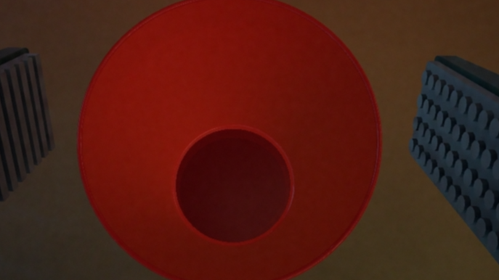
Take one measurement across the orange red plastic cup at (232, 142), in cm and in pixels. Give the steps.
Physical span ≈ 7.8 cm
Edge pixels: (76, 142), (381, 142)
Span in pixels = 381 - 76 = 305 px
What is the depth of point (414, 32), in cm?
24.5
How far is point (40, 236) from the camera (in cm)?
23.3
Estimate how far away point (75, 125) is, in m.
0.240
